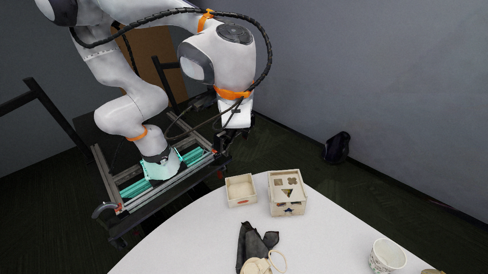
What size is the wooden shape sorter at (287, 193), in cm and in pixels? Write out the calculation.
True span ≈ 19.4 cm
Edges: (285, 169), (289, 215)
Span in pixels = √((289 − 285)² + (215 − 169)²) = 46 px
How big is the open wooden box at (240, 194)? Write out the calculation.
True span ≈ 14.4 cm
Edges: (237, 175), (243, 205)
Span in pixels = √((243 − 237)² + (205 − 175)²) = 31 px
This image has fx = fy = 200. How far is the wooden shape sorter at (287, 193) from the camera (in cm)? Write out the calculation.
Distance from the camera = focal length × true span / span in pixels = 200 × 19.4 / 46 = 84.3 cm
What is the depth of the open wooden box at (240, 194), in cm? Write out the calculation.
Distance from the camera = focal length × true span / span in pixels = 200 × 14.4 / 31 = 92.9 cm
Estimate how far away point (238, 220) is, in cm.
85.6
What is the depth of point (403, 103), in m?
1.41
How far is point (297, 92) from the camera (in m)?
2.09
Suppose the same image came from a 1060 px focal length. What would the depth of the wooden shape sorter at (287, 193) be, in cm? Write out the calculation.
Distance from the camera = focal length × true span / span in pixels = 1060 × 19.4 / 46 = 447.0 cm
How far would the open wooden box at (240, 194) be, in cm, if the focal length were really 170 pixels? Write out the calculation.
Distance from the camera = focal length × true span / span in pixels = 170 × 14.4 / 31 = 79.0 cm
